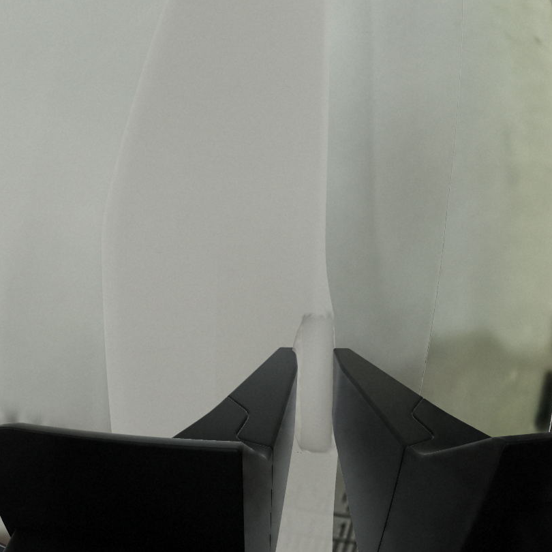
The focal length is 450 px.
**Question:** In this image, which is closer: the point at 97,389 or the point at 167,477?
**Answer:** the point at 167,477

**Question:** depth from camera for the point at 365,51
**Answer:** 153 millimetres

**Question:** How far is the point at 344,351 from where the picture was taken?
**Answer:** 104 millimetres

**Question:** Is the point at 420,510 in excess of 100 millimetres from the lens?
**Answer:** nope

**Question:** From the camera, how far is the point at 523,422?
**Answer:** 132 millimetres

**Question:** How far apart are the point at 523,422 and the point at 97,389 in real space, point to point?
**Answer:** 143 millimetres

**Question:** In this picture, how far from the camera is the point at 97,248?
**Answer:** 143 millimetres

